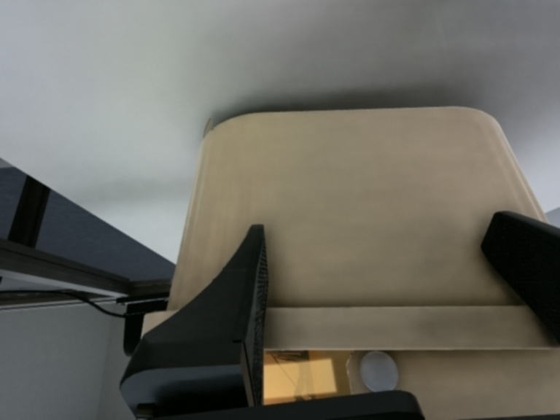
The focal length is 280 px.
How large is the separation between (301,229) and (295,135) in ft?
0.200

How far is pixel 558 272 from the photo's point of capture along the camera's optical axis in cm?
9.6

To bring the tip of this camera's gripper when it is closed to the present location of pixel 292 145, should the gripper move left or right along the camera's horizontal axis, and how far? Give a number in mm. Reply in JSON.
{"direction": "left", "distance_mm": 36}

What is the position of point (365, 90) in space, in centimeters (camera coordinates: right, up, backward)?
(5.6, 7.8, -18.2)

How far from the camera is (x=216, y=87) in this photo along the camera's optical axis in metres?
0.170

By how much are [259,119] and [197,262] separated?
0.305 ft

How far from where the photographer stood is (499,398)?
0.360 ft

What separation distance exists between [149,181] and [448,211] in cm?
24.8

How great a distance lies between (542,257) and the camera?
0.331ft

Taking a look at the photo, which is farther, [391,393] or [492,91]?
[492,91]

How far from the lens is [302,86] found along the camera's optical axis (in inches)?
6.87

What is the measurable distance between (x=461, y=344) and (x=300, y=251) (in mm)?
72

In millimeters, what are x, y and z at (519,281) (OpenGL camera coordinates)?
(96, -29, -111)

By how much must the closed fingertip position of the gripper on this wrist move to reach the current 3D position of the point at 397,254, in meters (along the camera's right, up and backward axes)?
(0.012, -0.009, -0.006)

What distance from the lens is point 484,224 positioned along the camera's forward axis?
0.136 m

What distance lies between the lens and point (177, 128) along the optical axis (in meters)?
0.202

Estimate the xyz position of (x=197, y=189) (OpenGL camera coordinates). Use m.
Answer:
(-0.052, 0.013, -0.173)

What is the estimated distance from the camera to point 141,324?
1.868 feet

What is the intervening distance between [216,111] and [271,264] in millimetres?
116

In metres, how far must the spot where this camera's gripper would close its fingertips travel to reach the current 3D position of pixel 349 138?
0.067

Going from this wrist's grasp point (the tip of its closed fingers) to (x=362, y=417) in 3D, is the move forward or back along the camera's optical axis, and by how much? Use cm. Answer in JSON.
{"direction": "back", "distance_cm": 8.0}

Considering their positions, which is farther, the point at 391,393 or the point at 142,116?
the point at 142,116

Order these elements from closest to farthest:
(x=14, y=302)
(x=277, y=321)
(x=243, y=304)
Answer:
(x=243, y=304) < (x=277, y=321) < (x=14, y=302)

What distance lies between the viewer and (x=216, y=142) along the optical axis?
17.7cm

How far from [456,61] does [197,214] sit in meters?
0.178

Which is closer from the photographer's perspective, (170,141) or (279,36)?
(279,36)

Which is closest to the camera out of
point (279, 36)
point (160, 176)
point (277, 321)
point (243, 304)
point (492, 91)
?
point (243, 304)
